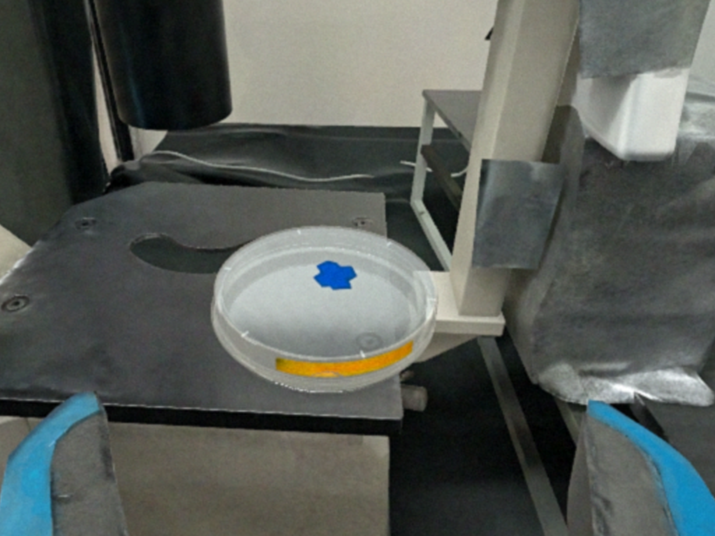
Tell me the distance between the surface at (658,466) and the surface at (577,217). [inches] ~4.2 inches.
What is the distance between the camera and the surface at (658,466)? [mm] ~117 millimeters.
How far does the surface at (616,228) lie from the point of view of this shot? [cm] ~20.4 centimeters.
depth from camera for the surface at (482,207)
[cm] ~21.6 centimeters.
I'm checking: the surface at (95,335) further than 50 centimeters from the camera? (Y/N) N.
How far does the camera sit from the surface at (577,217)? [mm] ~201 millimeters.
